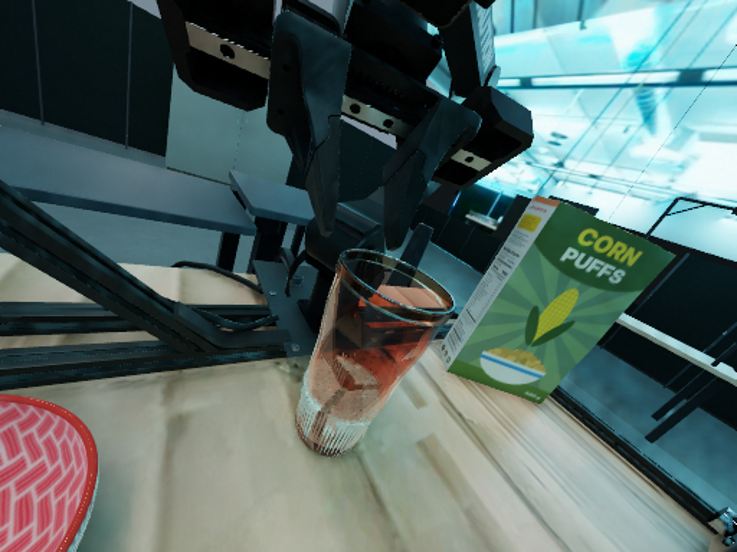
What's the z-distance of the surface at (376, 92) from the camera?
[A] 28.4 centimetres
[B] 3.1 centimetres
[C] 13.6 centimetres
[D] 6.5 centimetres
C
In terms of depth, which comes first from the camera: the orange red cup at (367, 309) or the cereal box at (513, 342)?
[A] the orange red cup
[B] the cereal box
A
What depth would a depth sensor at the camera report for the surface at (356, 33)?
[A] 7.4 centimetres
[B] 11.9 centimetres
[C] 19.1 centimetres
B
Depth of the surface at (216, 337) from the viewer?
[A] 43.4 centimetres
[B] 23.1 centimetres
B
